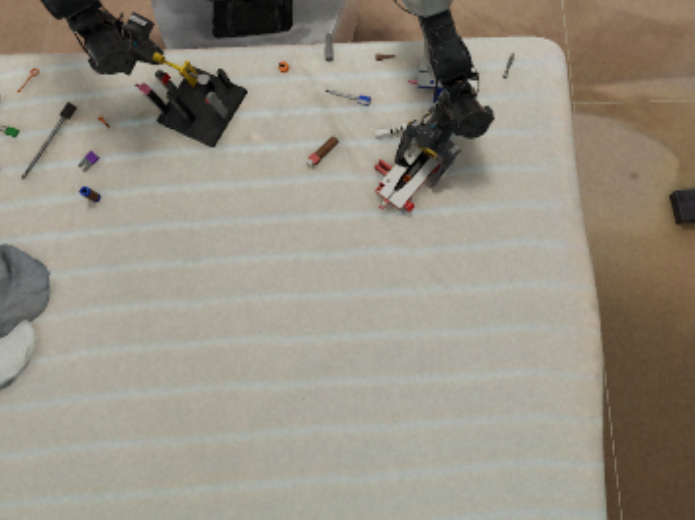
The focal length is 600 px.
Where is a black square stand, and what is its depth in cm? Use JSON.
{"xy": [207, 116], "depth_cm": 127.0}
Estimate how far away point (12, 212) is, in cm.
123.2
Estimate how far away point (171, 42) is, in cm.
156.7
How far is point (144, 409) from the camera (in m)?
1.095
